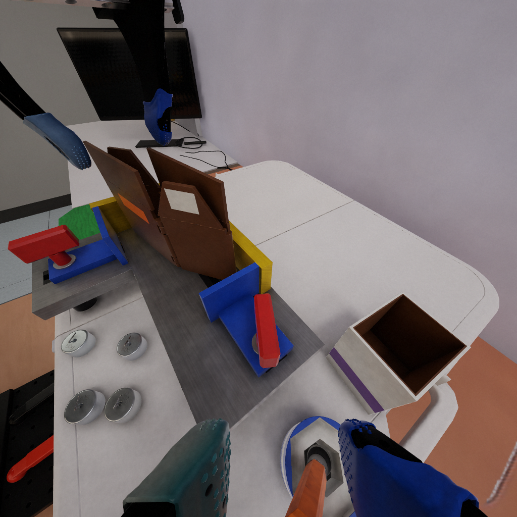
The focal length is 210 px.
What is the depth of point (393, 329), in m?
0.204
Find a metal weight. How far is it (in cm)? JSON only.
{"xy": [85, 344], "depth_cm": 21.4}
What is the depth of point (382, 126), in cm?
44.8
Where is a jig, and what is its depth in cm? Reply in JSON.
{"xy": [255, 341], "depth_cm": 15.9}
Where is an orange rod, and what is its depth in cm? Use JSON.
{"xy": [308, 506], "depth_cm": 8.5}
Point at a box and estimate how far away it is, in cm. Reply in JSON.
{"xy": [403, 360], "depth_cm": 20.8}
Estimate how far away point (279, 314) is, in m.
0.185
